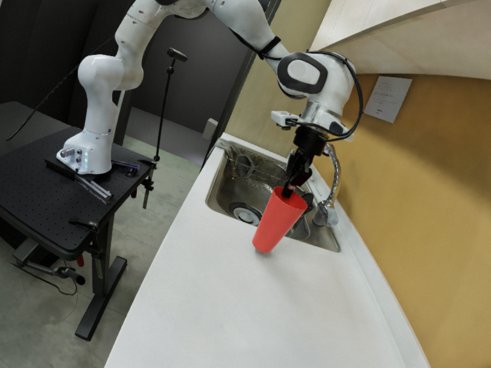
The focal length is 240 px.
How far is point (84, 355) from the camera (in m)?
0.673
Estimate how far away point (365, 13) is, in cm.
61.7
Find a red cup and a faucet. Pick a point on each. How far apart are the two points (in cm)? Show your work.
Red cup: at (283, 217), depth ≈ 51.3 cm
Faucet: at (323, 212), depth ≈ 86.2 cm
Offset across the image ≈ 21.2 cm
Depth offset = 86.2 - 51.3 = 34.9 cm
Distance = sqrt(offset across the image^2 + depth offset^2) = sqrt(21.2^2 + 34.9^2) = 40.8 cm
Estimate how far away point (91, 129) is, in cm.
64.8
